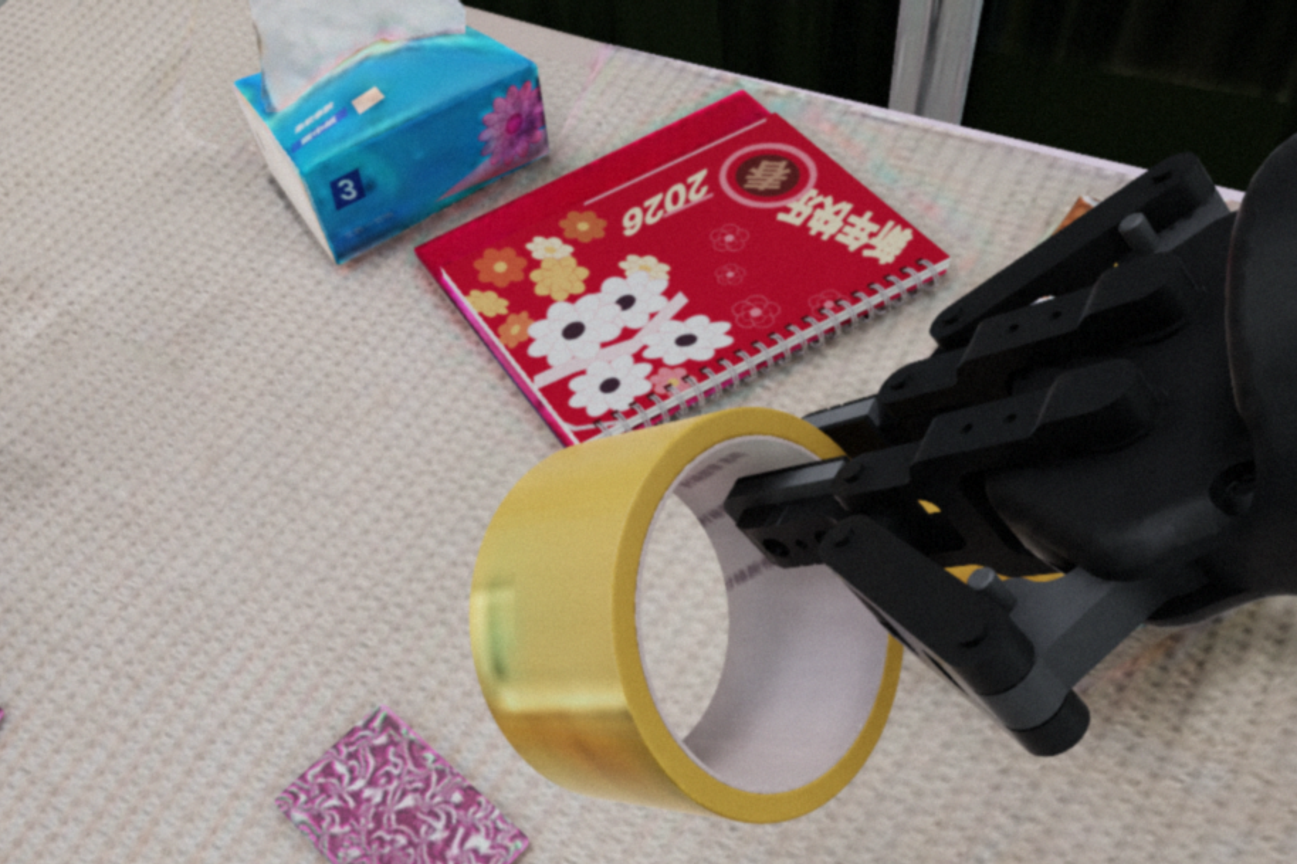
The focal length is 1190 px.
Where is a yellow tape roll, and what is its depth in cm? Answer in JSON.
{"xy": [775, 695], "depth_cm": 28.8}
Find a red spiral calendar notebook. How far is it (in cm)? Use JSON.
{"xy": [623, 246], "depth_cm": 59.6}
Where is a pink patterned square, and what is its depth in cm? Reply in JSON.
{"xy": [369, 819], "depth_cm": 45.2}
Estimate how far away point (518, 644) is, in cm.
24.7
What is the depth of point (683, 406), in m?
0.547
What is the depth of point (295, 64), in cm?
61.0
